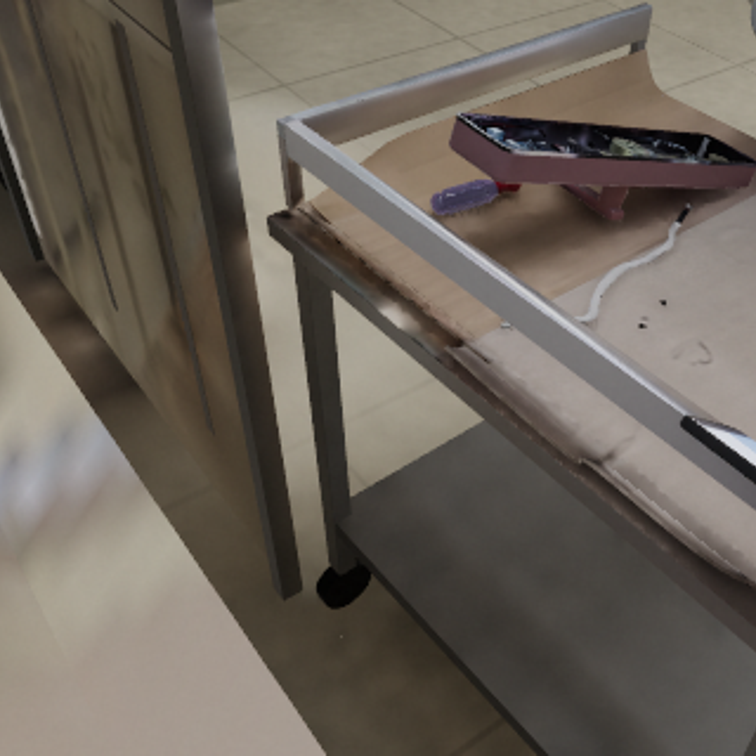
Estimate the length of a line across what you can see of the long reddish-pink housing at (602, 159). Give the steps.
Physical span ~ 8.6 cm
Endpoints: (598, 212), (606, 125)
Apparent span = sqrt((606 - 598)**2 + (212 - 125)**2) = 87 px
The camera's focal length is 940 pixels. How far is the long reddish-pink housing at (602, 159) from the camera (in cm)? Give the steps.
Distance from the camera = focal length * physical span / apparent span = 940 * 8.6 / 87 = 92.9 cm
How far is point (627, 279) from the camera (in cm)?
86.4
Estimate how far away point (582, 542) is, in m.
1.24
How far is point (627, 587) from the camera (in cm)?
118.6
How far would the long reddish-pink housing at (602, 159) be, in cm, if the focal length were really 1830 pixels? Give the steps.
Distance from the camera = focal length * physical span / apparent span = 1830 * 8.6 / 87 = 180.9 cm
